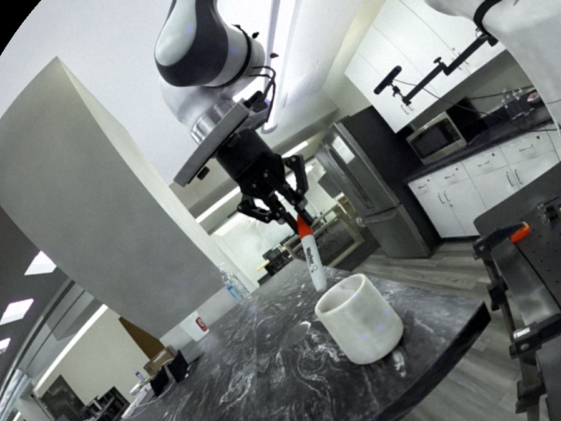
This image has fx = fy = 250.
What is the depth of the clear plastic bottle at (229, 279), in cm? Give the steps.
Actual span: about 30.3 cm
Edges: (218, 265), (246, 300)
Span in the image = sqrt((246 - 218)^2 + (300 - 265)^2) = 45 px
Distance from the camera = focal length * actual span / span in the image = 250 * 30.3 / 45 = 168.3 cm
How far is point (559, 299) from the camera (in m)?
0.15
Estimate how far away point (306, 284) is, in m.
0.96
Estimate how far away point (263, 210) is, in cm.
39.7
